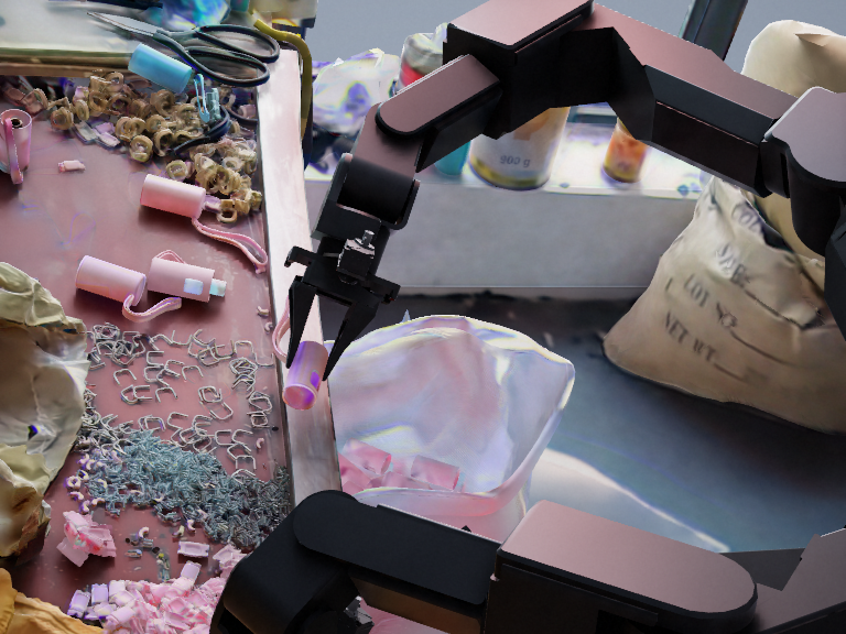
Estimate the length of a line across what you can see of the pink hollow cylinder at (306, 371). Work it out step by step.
True size ~ 6.5 cm
Opposite edges: (295, 409), (315, 341)
Size in the image = sqrt((315 - 295)**2 + (409 - 341)**2) = 71 px
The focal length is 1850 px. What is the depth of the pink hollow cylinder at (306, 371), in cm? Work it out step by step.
Depth = focal length * true size / size in the image = 1850 * 6.5 / 71 = 169.4 cm
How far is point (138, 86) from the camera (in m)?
1.939
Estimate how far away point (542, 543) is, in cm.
122.2
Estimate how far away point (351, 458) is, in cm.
243.5
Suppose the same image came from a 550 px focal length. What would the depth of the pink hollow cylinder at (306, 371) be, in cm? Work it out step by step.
Depth = focal length * true size / size in the image = 550 * 6.5 / 71 = 50.4 cm
